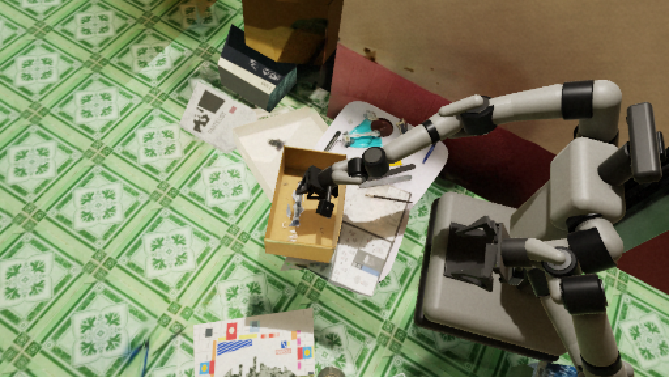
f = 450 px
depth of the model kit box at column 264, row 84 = 1.8 m
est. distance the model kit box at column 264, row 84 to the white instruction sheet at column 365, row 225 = 0.8 m
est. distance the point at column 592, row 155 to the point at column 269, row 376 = 1.1 m
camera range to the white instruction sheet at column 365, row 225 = 1.4 m
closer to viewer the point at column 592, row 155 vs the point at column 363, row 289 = the point at column 592, row 155
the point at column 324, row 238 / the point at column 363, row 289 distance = 0.2 m
